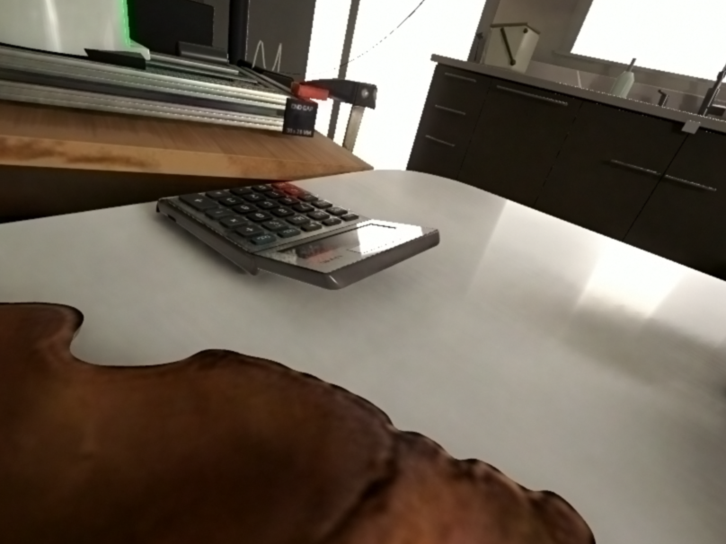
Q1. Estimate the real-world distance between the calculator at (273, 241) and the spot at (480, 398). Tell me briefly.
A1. About 5.0 inches, straight-line.

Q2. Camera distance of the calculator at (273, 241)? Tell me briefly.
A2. Somewhere near 8.3 inches.

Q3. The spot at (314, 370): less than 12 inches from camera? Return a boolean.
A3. true

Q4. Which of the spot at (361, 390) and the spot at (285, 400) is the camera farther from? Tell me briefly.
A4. The spot at (361, 390) is more distant.

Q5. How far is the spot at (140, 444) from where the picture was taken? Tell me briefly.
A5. Estimated at 3.1 inches.

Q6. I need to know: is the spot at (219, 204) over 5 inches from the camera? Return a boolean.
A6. true

